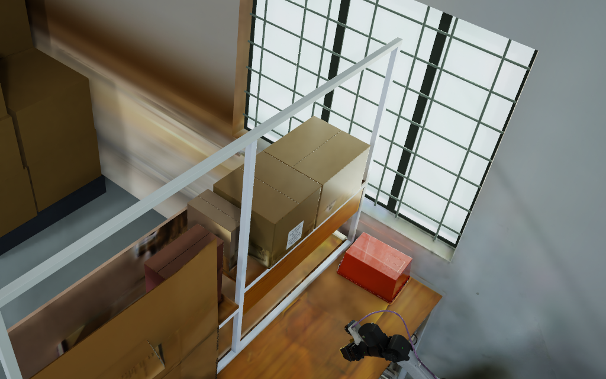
Say the depth of the carton near <341, 157>. In m, please. Roughly is fine. -> Around 2.6 meters.
How much distance separates the camera from the spot at pixel <511, 341>? In m, please. Roughly is fine. -> 3.1 meters or so.
the camera and the red plastic bin near <385, 278> more than 1.7 meters apart? Reply YES or NO. -> YES
Which is nearer in depth, the spot at pixel <537, 378> or the spot at pixel <570, 187>? -> the spot at pixel <570, 187>
Work out how far the spot at pixel <553, 85> is from the camera's viewpoint. In m, please. Roughly is fine. -> Estimated at 2.3 meters.
